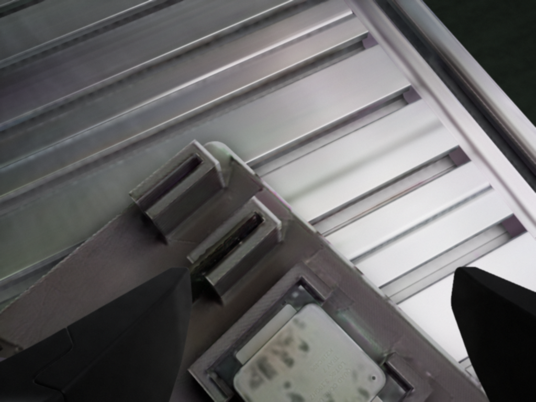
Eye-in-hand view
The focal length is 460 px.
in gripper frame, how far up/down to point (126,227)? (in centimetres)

down: 2.4

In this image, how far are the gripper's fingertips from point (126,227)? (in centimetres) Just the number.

12.1

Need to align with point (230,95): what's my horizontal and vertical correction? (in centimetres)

left: 3.6; up: 2.7

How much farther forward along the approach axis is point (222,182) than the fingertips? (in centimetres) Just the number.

9.7

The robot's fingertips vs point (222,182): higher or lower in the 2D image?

lower

